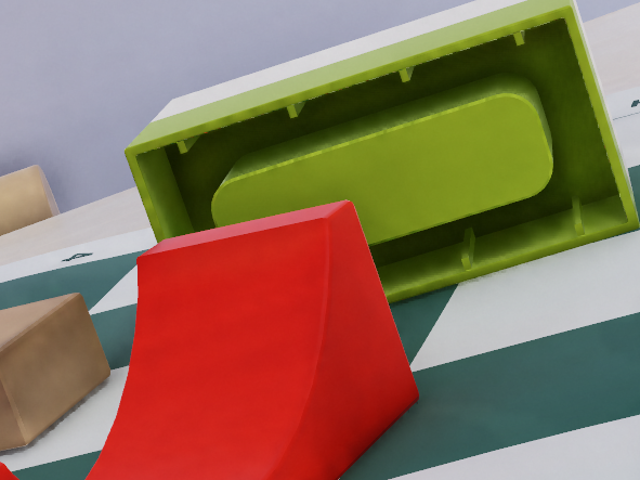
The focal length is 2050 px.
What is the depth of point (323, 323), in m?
0.222
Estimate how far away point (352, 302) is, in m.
0.227
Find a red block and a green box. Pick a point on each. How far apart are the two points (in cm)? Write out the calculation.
Red block: at (224, 423), depth ≈ 22.1 cm
Green box: at (494, 93), depth ≈ 27.5 cm
Offset across the image ≈ 5.3 cm
Depth offset = 27.5 − 22.1 = 5.4 cm
Total distance = √(offset across the image² + depth offset²) = √(5.3² + 5.4²) = 7.6 cm
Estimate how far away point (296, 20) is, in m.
0.507
